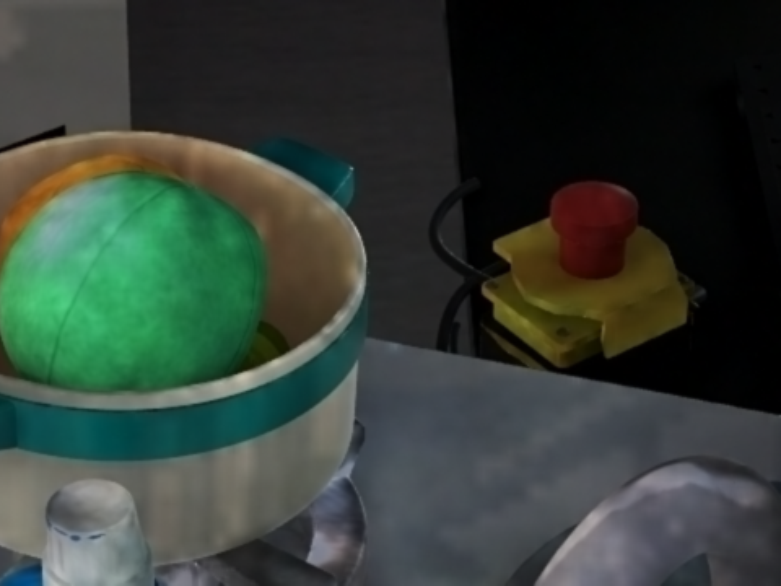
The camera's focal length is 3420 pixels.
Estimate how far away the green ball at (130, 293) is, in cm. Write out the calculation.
Actual span ~ 5.5 cm
Edges: (130, 171), (130, 390)
Apparent span = 390 - 171 = 219 px
Distance = focal length * actual span / apparent span = 3420 * 5.5 / 219 = 85.9 cm
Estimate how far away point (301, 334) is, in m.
0.929
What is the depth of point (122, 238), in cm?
81.8
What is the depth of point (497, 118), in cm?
176.9
